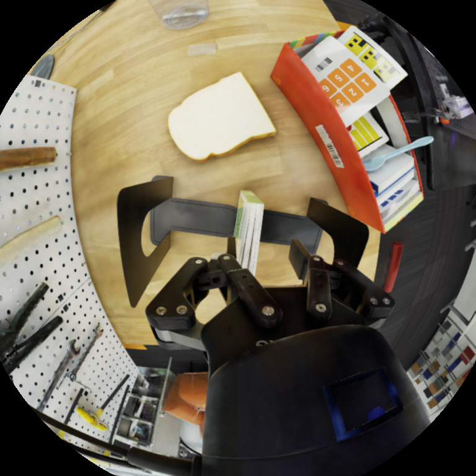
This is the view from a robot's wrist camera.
How far forward, along the gripper's axis, is the red box at (320, 121) from the tips of the jaws?
2.6 in

i need the depth for the spot at pixel (375, 87)
4.7 in

Which way should the end effector shift to line up with the light blue spoon at (378, 162), left or right?
Right

How much more forward travel do the fingers need to be level with the light blue spoon at (378, 162)?
1.7 in

What is the vertical displacement of the spot at pixel (375, 87) from the gripper axis in the gripper's frame?
7.5 in up

